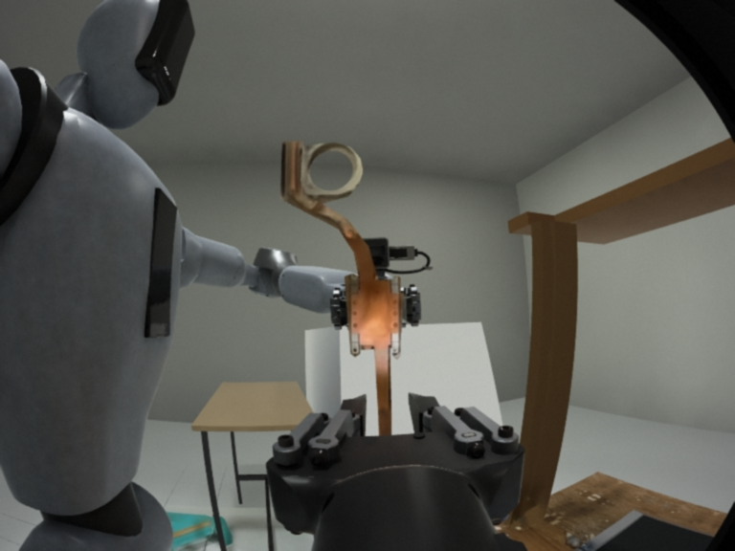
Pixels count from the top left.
Which object has the greater depth, the surface at (497, 440) or the copper heat pipe heatsink at (373, 327)?

copper heat pipe heatsink at (373, 327)

For this image, determine the depth of the surface at (267, 405). Use metres. Leave out the unit.

1.267

Camera-to-surface at (113, 461) range? Use metres. Leave out the unit.

0.225

Of the two, the surface at (133, 433) and the surface at (505, 473), which one is farther back?

surface at (133, 433)

How far away does the surface at (273, 488) sit from the point where this was shot? Use metres. Leave out the unit.

0.101

Taking 0.1 m as the threshold, is the surface at (150, 258) beyond it from the camera? Yes or no?

yes

